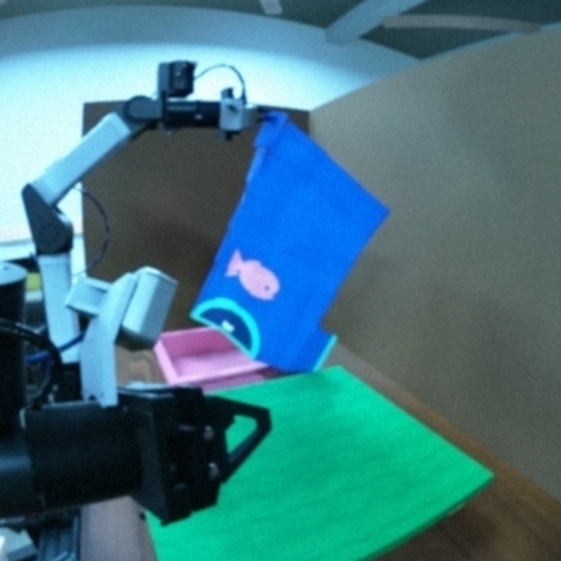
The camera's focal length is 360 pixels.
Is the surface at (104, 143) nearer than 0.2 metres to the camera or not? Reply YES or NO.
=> NO
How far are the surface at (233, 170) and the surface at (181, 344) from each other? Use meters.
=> 0.593 metres
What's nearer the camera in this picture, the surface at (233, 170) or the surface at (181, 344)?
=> The surface at (181, 344)
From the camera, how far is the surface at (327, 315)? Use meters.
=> 1.202 metres
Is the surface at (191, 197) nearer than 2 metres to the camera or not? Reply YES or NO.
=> YES
